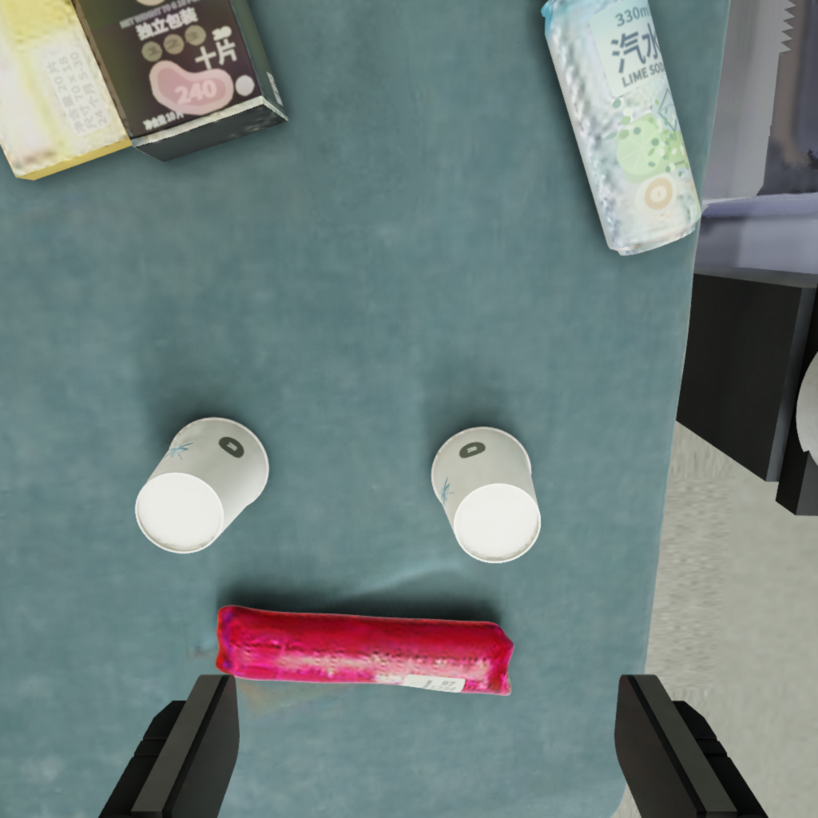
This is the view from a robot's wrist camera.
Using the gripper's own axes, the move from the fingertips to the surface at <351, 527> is 4.7 cm to the left, 9.6 cm down and 30.2 cm forward.
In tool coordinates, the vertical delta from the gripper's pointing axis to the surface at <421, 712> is 26.1 cm down.
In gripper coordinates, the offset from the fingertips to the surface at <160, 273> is 16.8 cm to the left, 8.8 cm up and 29.4 cm forward.
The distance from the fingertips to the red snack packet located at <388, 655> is 31.4 cm.
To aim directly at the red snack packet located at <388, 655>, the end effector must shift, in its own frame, down.
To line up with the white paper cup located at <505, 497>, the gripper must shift right.
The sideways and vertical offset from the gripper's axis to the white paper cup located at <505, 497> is 5.3 cm to the right and 4.1 cm down.
